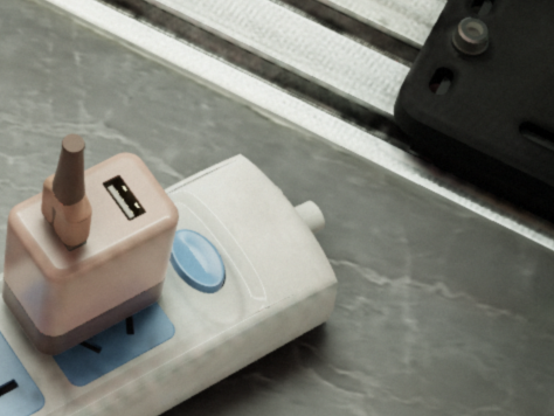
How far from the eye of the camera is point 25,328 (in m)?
0.56

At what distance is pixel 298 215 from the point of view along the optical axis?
604 mm

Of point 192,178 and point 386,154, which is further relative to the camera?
point 386,154

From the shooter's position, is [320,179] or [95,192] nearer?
[95,192]

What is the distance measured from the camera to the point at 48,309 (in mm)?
542

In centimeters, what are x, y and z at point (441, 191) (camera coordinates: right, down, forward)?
(5.1, -0.5, 65.3)

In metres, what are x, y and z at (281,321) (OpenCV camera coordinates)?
(0.001, 0.032, 0.591)

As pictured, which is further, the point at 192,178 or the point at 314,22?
the point at 314,22

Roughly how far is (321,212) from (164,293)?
76mm

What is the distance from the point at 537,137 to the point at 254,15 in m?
0.10

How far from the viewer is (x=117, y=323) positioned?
1.887ft

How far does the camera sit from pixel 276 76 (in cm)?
67.5

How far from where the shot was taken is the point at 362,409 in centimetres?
60.7

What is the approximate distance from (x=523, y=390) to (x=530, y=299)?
0.102ft

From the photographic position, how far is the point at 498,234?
2.113 ft

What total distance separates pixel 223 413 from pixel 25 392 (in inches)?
2.60

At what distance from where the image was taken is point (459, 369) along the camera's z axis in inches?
24.33
